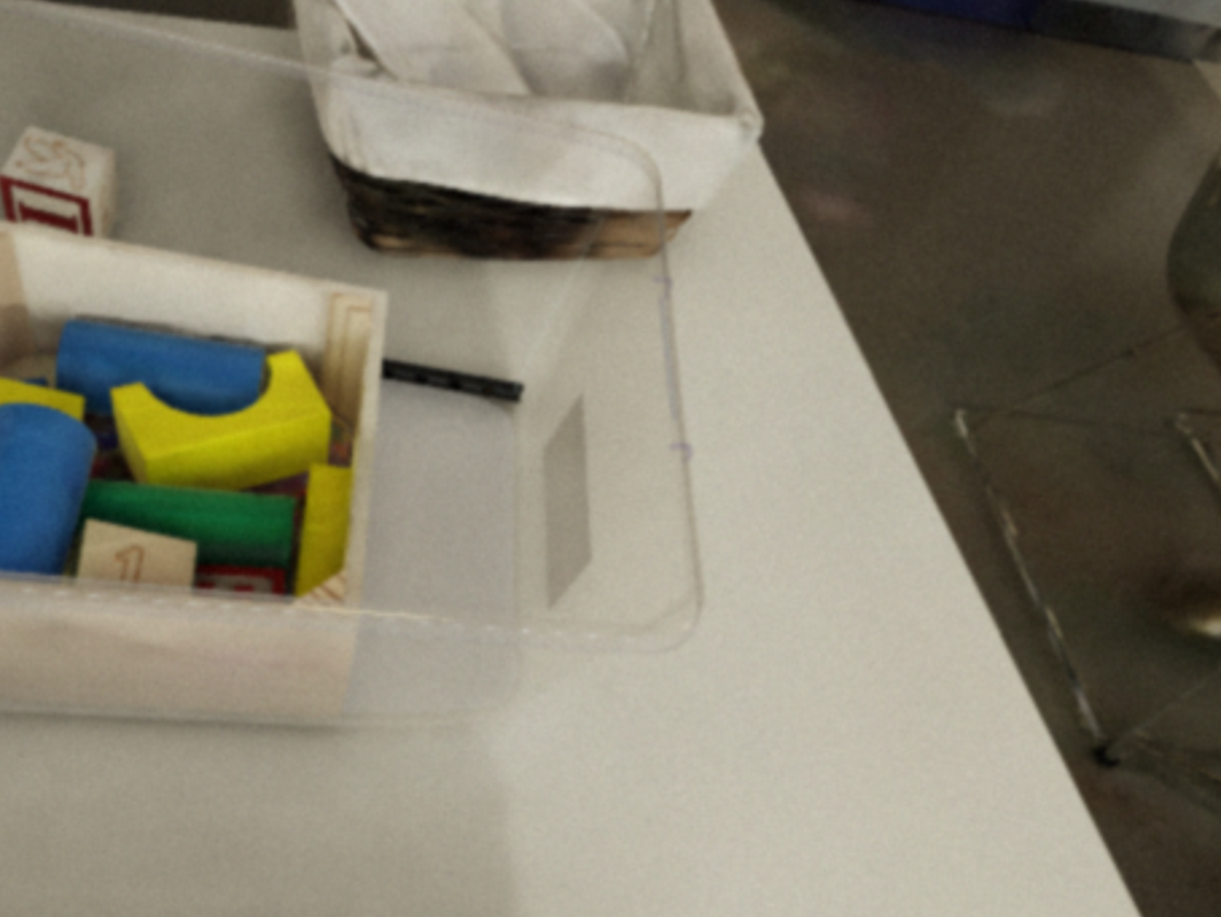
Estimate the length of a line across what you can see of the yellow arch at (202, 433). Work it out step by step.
Real span ~ 6.6 cm
Edge pixels: (121, 450), (328, 407)
Span in pixels = sqrt((328 - 121)**2 + (450 - 407)**2) = 211 px
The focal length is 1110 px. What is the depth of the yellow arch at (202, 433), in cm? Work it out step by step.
Depth = focal length * real span / span in pixels = 1110 * 6.6 / 211 = 34.7 cm
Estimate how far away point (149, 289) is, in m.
0.363
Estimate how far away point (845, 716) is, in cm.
43.4
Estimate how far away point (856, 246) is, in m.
1.860
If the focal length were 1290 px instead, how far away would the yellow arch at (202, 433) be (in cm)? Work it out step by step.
Depth = focal length * real span / span in pixels = 1290 * 6.6 / 211 = 40.4 cm
